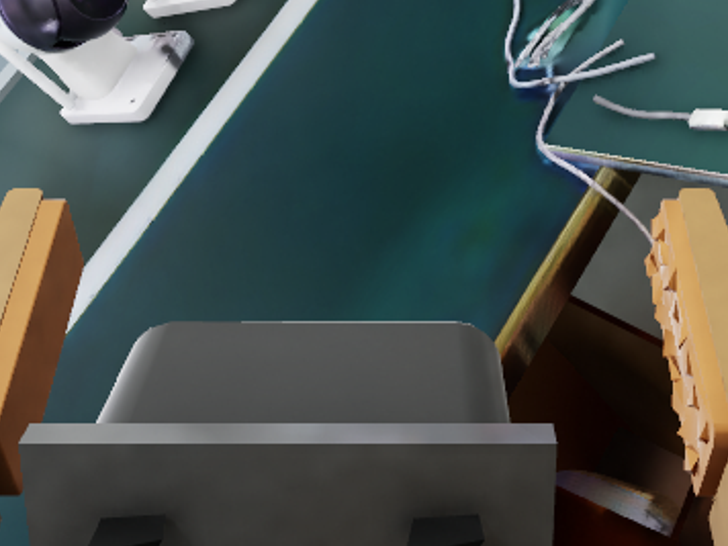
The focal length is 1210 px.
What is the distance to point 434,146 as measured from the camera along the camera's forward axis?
0.876m

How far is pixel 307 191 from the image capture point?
0.941 metres

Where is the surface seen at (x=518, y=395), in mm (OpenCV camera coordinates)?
(149, 117, 1174)

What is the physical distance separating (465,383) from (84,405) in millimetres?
922

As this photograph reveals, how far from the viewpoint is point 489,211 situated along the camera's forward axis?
2.629 ft

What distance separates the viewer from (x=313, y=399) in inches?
2.72

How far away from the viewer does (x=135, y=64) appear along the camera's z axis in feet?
3.980

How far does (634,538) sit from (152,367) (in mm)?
808

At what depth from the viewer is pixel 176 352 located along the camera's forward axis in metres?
0.075

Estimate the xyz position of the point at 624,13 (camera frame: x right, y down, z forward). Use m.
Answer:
(0.179, -0.178, 0.815)

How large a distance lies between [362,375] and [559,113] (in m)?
0.762

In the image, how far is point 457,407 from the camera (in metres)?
0.068

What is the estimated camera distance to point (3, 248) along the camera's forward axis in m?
0.144

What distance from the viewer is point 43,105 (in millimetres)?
1340

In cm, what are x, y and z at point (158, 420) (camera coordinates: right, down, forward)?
(-1.1, 0.8, 6.7)
